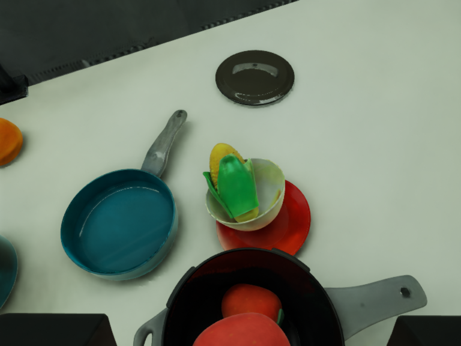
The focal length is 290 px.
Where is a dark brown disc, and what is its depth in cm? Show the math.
Position in the image: (273, 83)
Edges: (215, 77), (294, 77)
Size in the image = 294 - 215 = 79 px
Actual size ≈ 11.2 cm
Distance = focal length · actual size / size in the image = 290 · 11.2 / 79 = 41.1 cm
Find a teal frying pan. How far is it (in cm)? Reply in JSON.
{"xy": [115, 231], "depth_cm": 31.0}
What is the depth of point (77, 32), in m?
0.843
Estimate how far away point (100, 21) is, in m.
0.867
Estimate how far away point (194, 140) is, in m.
0.370
